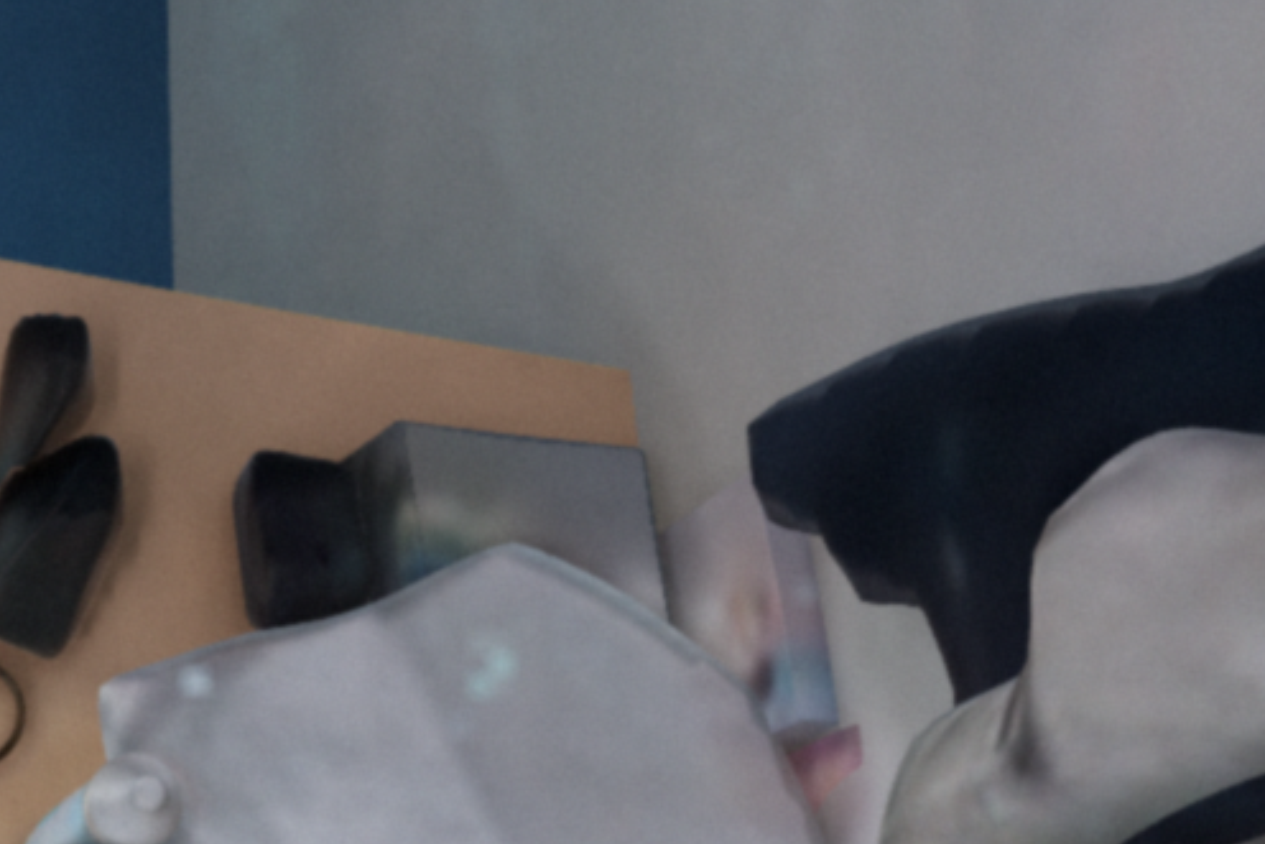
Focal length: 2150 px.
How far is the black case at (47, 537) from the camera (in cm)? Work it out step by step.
Actual size ≈ 10.4 cm
Opposite edges: (1, 642), (92, 436)
Size in pixels = √((92 − 1)² + (642 − 436)²) = 225 px
Distance = focal length × actual size / size in pixels = 2150 × 10.4 / 225 = 99.4 cm
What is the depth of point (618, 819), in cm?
100.0
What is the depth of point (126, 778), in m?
0.898
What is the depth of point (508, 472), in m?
1.100
